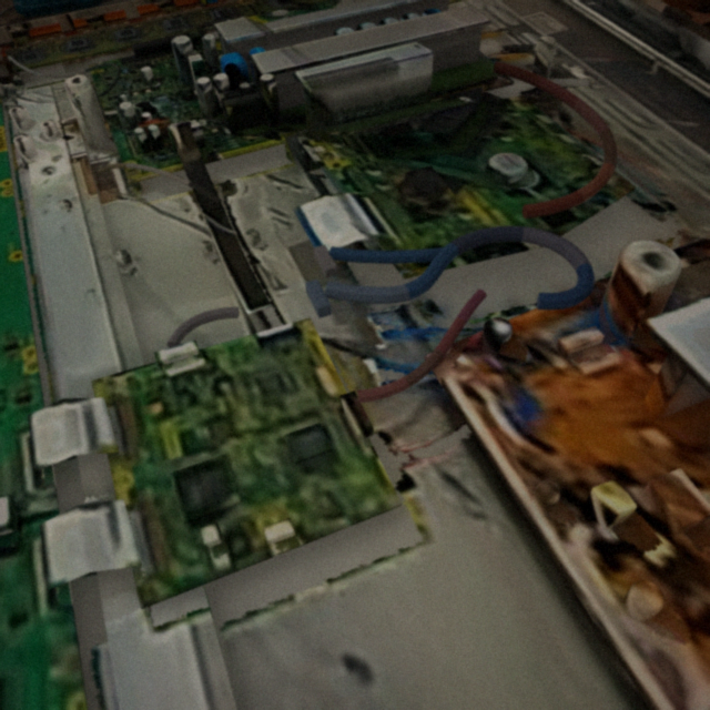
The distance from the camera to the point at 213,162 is 0.481 m.
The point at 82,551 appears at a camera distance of 0.271 m.
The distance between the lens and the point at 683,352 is 0.277 m.
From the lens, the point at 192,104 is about 0.504 m away.
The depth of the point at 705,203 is 0.435 m.
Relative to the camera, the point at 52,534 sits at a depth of 0.279 m.
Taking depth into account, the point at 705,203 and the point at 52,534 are 0.420 m apart.
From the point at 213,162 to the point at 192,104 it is 0.058 m.
